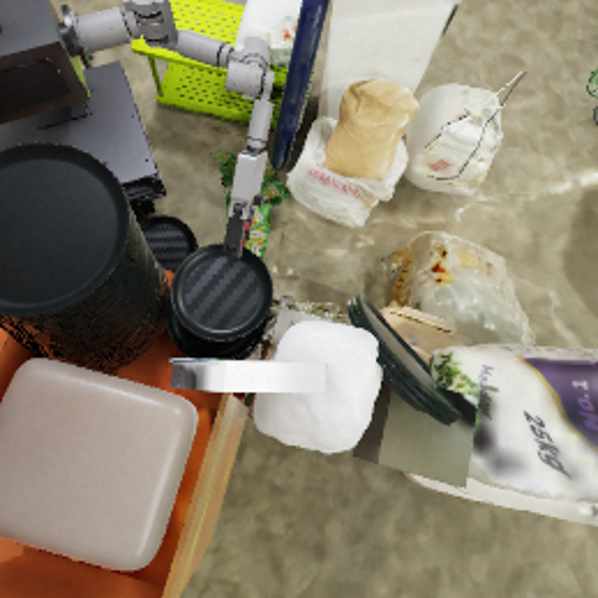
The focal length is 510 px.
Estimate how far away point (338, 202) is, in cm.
208.8
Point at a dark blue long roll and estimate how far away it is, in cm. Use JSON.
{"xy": [303, 38], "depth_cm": 171.1}
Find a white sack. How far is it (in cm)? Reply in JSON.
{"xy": [317, 190], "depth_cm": 206.7}
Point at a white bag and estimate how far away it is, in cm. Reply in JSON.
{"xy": [453, 98], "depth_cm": 194.3}
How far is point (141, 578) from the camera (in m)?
1.234
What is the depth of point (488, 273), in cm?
194.8
